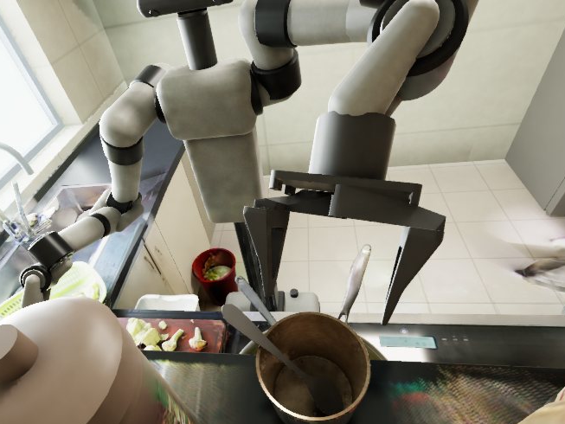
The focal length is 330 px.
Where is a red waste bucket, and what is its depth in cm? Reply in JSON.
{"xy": [219, 292], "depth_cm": 176.5}
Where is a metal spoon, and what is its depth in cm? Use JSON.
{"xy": [329, 400], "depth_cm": 26.1}
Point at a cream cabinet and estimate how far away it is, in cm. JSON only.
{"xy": [172, 219], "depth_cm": 155.3}
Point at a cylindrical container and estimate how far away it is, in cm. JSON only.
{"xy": [41, 423], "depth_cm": 12.0}
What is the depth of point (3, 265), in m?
1.243
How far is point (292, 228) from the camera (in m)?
2.236
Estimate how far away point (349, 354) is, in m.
0.257
